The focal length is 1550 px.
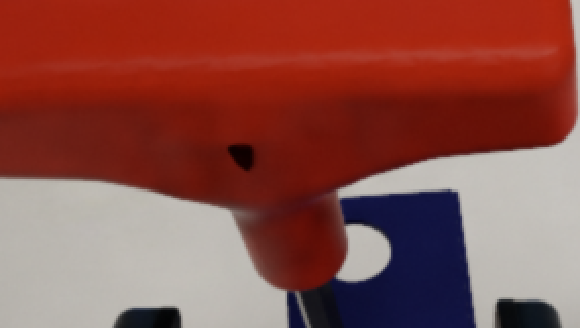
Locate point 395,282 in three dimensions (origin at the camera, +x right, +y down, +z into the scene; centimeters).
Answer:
(1.4, 1.6, 20.4)

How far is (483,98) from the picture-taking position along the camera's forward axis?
132mm

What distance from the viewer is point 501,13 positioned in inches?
5.21

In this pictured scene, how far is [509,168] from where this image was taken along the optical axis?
1.035 ft

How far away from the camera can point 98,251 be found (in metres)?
0.309

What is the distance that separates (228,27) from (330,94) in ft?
0.035

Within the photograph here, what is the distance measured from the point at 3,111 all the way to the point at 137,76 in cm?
1.2

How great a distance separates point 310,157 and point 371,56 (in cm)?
1.3

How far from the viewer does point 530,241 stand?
0.304 meters

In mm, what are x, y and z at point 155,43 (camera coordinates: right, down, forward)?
(-12, -10, 134)

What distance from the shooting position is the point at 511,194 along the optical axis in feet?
1.022

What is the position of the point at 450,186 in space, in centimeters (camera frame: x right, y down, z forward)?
(3.3, 0.5, 31.4)

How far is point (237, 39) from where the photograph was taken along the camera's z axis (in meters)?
0.133

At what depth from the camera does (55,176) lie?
14.4 cm

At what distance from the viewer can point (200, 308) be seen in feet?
0.983
